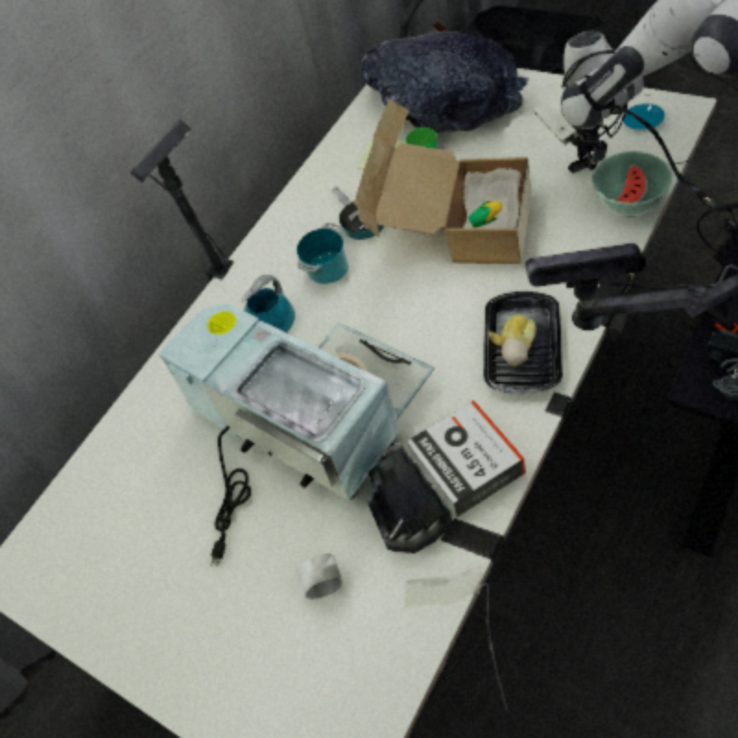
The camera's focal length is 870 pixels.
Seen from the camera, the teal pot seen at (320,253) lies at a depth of 2.10 metres.
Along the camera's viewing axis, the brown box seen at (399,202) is 1.96 metres out.
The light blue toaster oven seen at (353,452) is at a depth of 1.61 metres.
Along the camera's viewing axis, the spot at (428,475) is 1.68 metres out.
